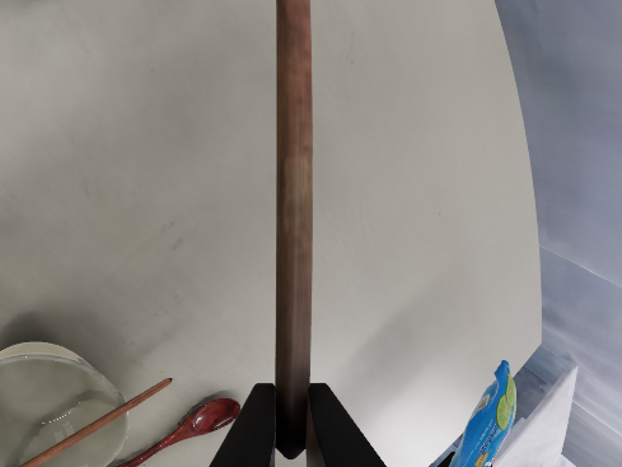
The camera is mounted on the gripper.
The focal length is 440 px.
[request] From the camera's point of view, is the dark red utensil seen at (204, 420) or the brown wooden utensil seen at (290, 432) farther away? Tell me briefly.
[reply] The dark red utensil is further.
[request] How far back from the lens is point (468, 17)? Use cm. Tell me briefly.
[reply] It's 38.2 centimeters away.
[request] the camera and point (190, 271) less than 21 centimeters apart? Reply YES or NO.
[reply] NO.
[request] What is the distance between the dark red utensil seen at (204, 420) and the brown wooden utensil seen at (290, 432), measured point to point? Use cm. Tell me briefly.
[reply] The distance is about 33.0 centimeters.
[request] What's the z-distance of point (260, 344) from the camera? Use cm. Tell me briefly.
[reply] About 37.9 centimeters from the camera.
[request] How far off is point (288, 393) from point (366, 458)? Use cm. Tell me briefly.
[reply] Estimated: 2.2 centimeters.
